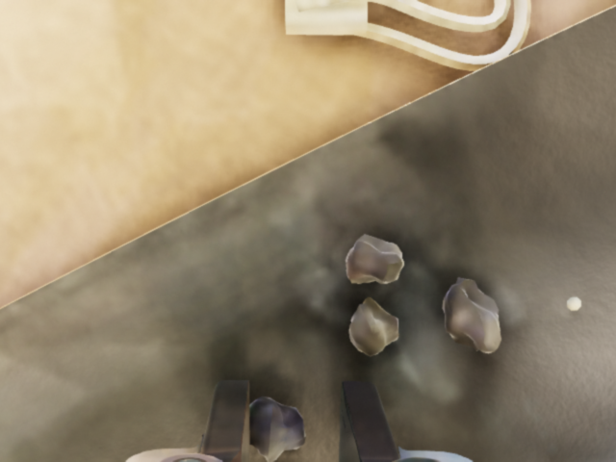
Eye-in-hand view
Compared with the jaws, the point at (442, 438) is off to the right.
Compared with the jaws, the point at (414, 435) is off to the right.
Compared with the jaws, the point at (189, 435) is off to the left.
